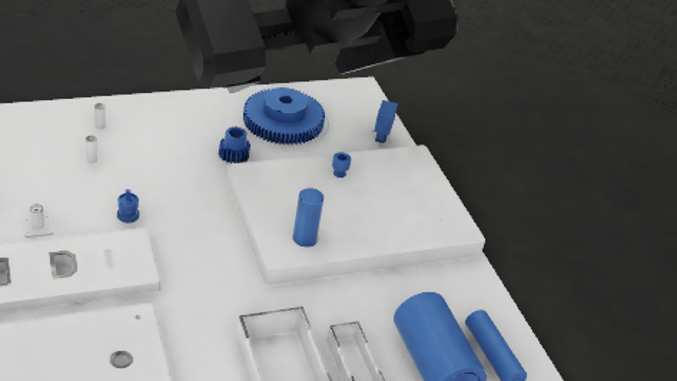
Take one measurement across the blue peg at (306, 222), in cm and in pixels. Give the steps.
Physical span ≈ 3.8 cm
Edges: (303, 246), (312, 187)
Apparent span = √((312 − 303)² + (246 − 187)²) = 60 px
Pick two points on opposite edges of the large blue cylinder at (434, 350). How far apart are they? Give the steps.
Physical span ≈ 3.2 cm
Edges: (413, 361), (465, 335)
Apparent span = √((465 − 413)² + (361 − 335)²) = 58 px
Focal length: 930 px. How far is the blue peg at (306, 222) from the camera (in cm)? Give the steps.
Depth = focal length × physical span ÷ apparent span = 930 × 3.8 ÷ 60 = 58.9 cm
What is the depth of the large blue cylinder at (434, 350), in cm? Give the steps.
Depth = focal length × physical span ÷ apparent span = 930 × 3.2 ÷ 58 = 51.3 cm
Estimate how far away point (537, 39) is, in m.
0.87
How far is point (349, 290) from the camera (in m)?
0.58
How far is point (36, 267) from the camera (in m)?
0.55
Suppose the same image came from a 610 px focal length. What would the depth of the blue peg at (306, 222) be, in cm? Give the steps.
Depth = focal length × physical span ÷ apparent span = 610 × 3.8 ÷ 60 = 38.6 cm
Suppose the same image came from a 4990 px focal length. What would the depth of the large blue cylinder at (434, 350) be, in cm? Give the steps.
Depth = focal length × physical span ÷ apparent span = 4990 × 3.2 ÷ 58 = 275.3 cm
